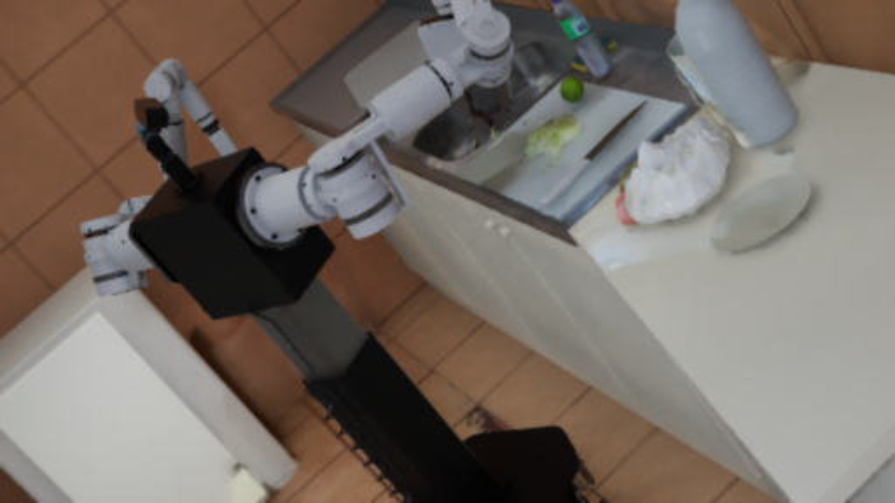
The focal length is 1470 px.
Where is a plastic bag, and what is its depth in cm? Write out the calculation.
Position in the image: (679, 166)
Opposite edges: (615, 201), (728, 148)
Span in pixels = √((728 - 615)² + (201 - 148)²) = 125 px
True span ≈ 22.9 cm
Depth = focal length × true span / span in pixels = 1470 × 22.9 / 125 = 269.3 cm
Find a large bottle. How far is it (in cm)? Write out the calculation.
Position in the image: (757, 84)
Opposite edges: (704, 85), (763, 50)
Span in pixels = √((763 - 704)² + (85 - 50)²) = 69 px
True span ≈ 11.6 cm
Depth = focal length × true span / span in pixels = 1470 × 11.6 / 69 = 247.1 cm
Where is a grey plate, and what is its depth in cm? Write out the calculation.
Position in the image: (747, 210)
Opposite edges: (713, 244), (809, 180)
Span in pixels = √((809 - 713)² + (244 - 180)²) = 115 px
True span ≈ 18.8 cm
Depth = focal length × true span / span in pixels = 1470 × 18.8 / 115 = 240.3 cm
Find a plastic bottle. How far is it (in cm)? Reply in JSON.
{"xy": [602, 62], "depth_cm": 331.5}
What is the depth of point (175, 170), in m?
2.943
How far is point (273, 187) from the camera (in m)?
2.819
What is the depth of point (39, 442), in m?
4.266
